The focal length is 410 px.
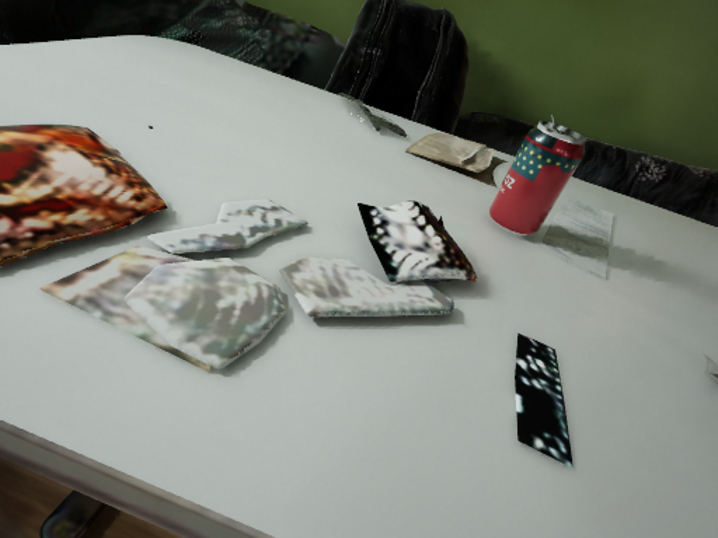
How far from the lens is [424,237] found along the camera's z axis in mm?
373

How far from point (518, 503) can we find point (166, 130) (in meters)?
0.49

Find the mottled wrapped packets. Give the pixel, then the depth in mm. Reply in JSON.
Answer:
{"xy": [171, 296], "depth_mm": 261}

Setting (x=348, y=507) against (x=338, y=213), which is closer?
(x=348, y=507)

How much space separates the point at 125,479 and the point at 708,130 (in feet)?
5.00

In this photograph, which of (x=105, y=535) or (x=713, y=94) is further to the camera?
(x=713, y=94)

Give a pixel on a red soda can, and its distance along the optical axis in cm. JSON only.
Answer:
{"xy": [540, 187], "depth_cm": 45.4}

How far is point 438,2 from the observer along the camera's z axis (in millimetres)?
1176

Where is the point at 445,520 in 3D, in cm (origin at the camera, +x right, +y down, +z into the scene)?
(4.3, 12.5, 20.2)

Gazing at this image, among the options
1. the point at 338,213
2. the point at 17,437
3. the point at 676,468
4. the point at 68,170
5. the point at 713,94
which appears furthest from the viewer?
the point at 713,94

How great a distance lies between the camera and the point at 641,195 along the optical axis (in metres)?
1.12

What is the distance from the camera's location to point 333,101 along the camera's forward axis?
2.503 feet

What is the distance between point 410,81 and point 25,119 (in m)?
0.76

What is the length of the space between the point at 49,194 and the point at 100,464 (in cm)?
21.1

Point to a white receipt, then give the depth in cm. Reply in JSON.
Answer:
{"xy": [584, 241], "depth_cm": 53.0}

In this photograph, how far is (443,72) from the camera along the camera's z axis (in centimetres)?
97.3

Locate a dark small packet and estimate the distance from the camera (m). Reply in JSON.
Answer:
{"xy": [408, 227], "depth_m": 0.380}

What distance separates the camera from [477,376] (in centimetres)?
28.7

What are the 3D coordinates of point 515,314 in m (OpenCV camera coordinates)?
(0.139, 0.040, 0.360)

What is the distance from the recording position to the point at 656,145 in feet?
3.91

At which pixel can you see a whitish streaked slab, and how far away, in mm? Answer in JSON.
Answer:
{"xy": [327, 290], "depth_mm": 305}

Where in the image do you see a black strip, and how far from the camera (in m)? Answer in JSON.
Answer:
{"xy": [547, 425], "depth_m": 0.265}

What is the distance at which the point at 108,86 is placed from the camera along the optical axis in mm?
538
